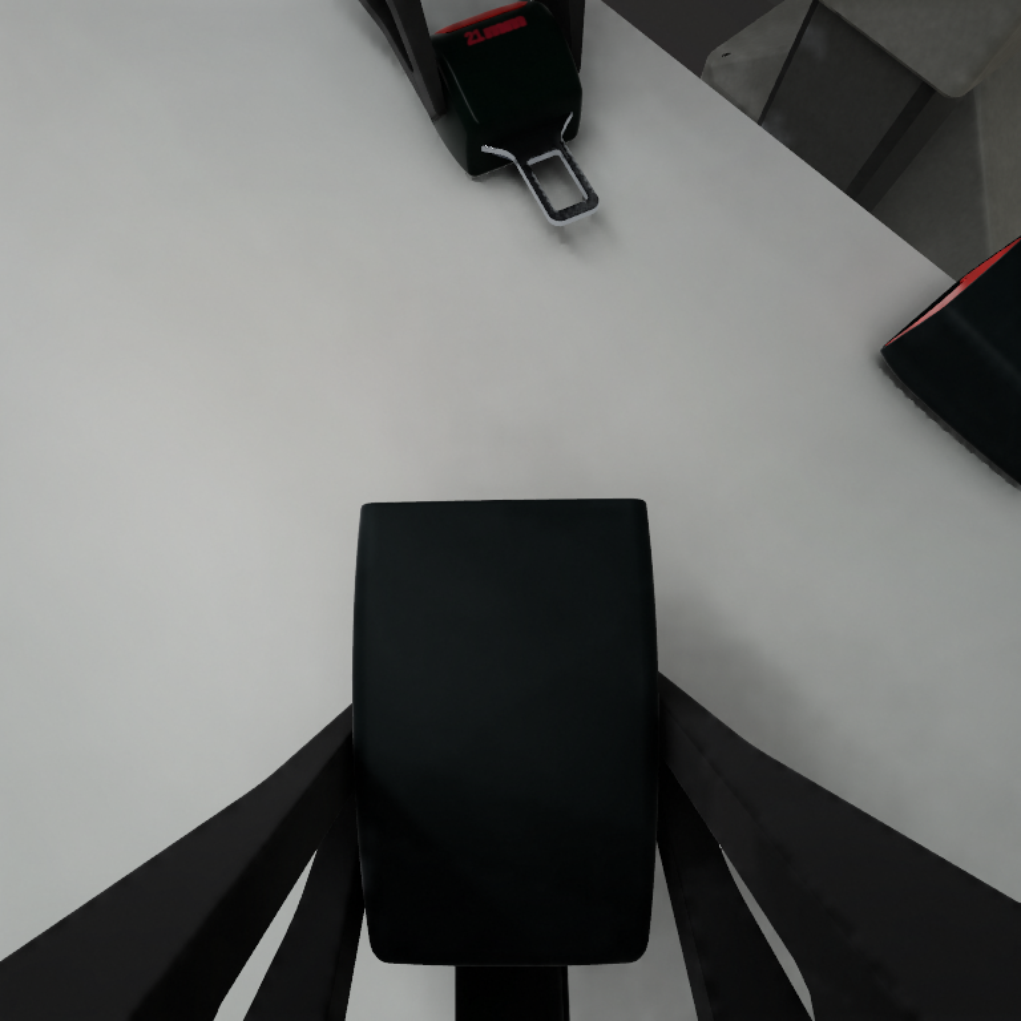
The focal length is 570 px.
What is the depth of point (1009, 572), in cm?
17.7
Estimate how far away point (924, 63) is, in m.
0.395
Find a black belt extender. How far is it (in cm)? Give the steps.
Pixel: (488, 101)
Opposite edges: (477, 14), (542, 211)
Span in pixels = sqrt((542 - 477)^2 + (211 - 14)^2) = 207 px
True span ≈ 7.1 cm
Distance = focal length * true span / span in pixels = 570 * 7.1 / 207 = 19.6 cm
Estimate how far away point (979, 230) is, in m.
0.604
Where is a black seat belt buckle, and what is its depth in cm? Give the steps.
Pixel: (519, 783)
Opposite edges: (353, 759), (659, 759)
Span in pixels = 659 - 353 = 306 px
True span ≈ 4.6 cm
Distance = focal length * true span / span in pixels = 570 * 4.6 / 306 = 8.6 cm
